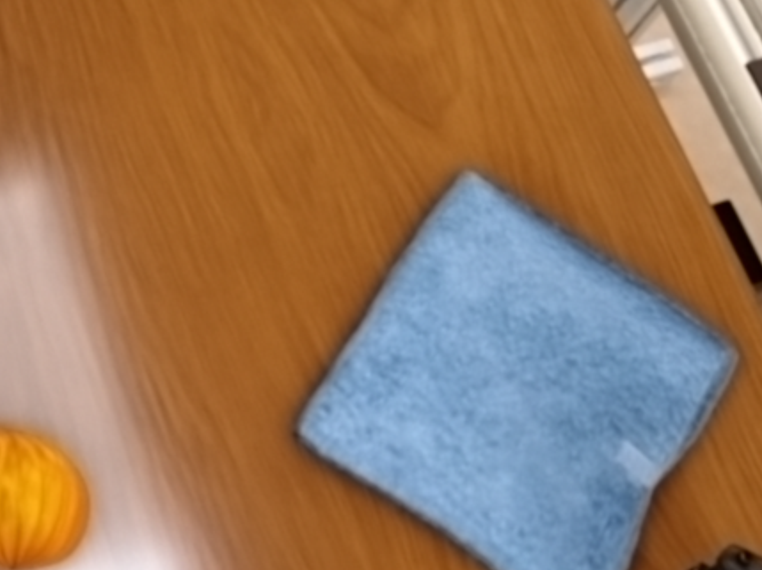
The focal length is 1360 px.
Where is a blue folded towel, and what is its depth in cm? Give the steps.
Pixel: (574, 430)
Edges: (371, 306), (653, 488)
Size in the image = √((653 - 371)² + (488 - 306)²) = 336 px
True size ≈ 14.2 cm
Depth = focal length × true size / size in the image = 1360 × 14.2 / 336 = 57.5 cm
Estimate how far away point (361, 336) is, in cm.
58.1
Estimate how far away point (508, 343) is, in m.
0.590
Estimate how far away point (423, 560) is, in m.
0.564
